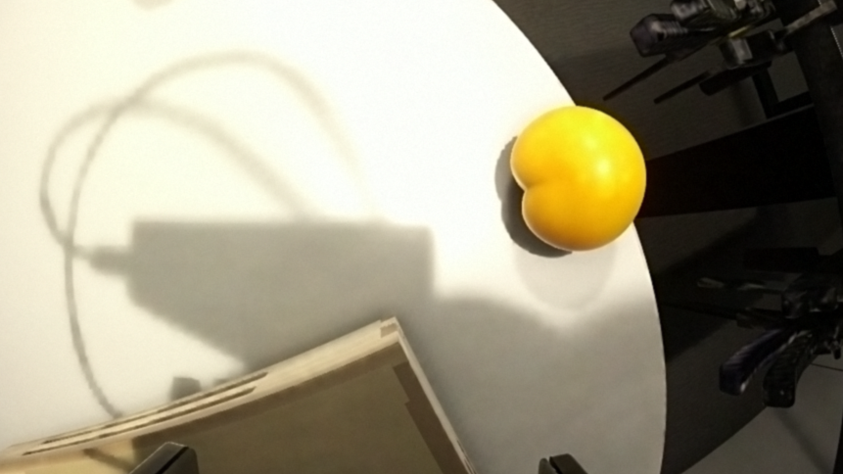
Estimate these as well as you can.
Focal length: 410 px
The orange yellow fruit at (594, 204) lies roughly 0.118 metres from the fingertips.
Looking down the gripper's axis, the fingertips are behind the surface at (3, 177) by 0.082 metres.
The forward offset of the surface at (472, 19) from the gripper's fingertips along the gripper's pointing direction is 0.089 metres.
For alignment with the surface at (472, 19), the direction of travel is right.
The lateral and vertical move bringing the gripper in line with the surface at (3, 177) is 0.247 metres to the left and 0.091 metres up.
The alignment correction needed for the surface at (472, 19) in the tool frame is 0.049 metres to the right and 0.175 metres up.
